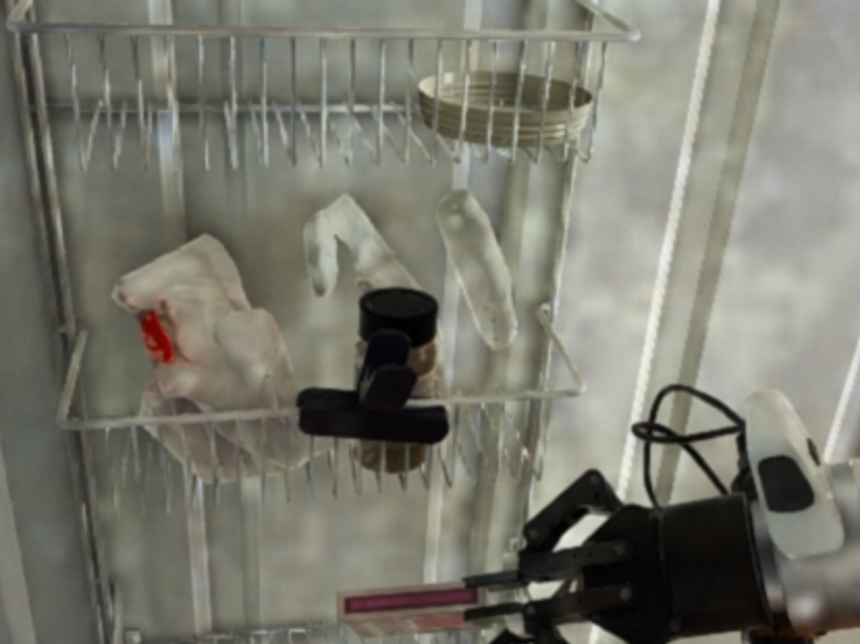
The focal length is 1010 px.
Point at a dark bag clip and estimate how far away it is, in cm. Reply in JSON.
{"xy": [383, 370], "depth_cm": 50.9}
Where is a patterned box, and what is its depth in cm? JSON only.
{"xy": [401, 618], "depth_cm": 62.2}
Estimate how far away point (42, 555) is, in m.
0.687
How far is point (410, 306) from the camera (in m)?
0.559
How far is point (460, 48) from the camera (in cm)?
58.1
